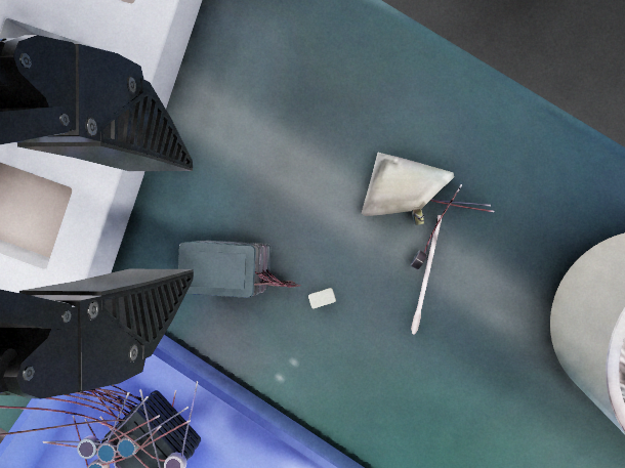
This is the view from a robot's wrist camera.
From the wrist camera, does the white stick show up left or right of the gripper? right
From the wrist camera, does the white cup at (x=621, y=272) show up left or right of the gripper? right
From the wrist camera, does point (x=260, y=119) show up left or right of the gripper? right
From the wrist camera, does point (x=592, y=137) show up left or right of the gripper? right
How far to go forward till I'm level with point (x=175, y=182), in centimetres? roughly 5.5 centimeters
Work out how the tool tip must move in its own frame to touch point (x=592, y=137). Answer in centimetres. right 19.5 centimeters, up 4.1 centimeters, forward 5.5 centimeters
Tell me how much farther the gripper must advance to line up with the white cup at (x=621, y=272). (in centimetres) roughly 0.5 centimeters
